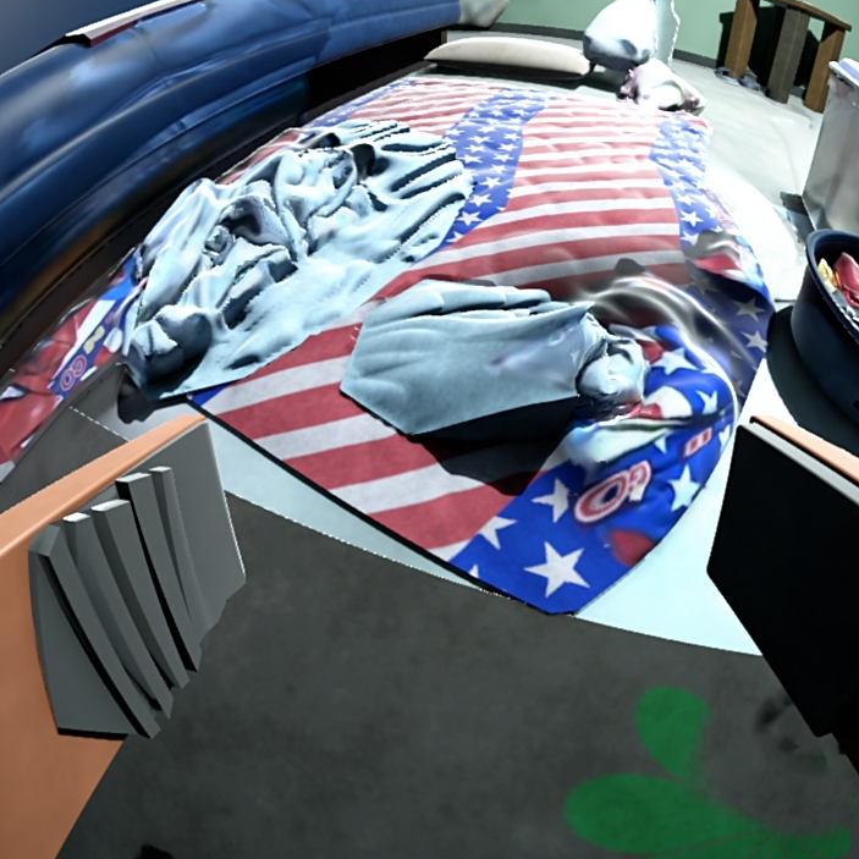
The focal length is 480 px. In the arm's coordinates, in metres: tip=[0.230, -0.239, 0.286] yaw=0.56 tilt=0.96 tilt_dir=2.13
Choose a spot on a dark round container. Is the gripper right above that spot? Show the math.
Dark round container: pixel (826, 339)
Going straight down, the gripper lands at: (470, 680)
Gap right in the picture ≈ 0.312 m
Gap up in the picture ≈ 0.228 m
Picture right, in the arm's axes = (cos(yaw), sin(yaw)) = (cos(0.56), sin(0.56)) = (0.847, 0.531)
Picture up, in the arm's axes = (-sin(yaw), cos(yaw)) = (-0.531, 0.847)
Move = gap right × picture right + gap up × picture up = 0.312 × (0.847, 0.531) + 0.228 × (-0.531, 0.847) = (0.143, 0.359) m
Target = tip + move = (0.230, -0.239) + (0.143, 0.359) = (0.373, 0.120) m
Distance to move = √(0.143² + 0.359²) = 0.386 m
Lined up (within 0.02 m)? 0.386 ≥ 0.02, so no
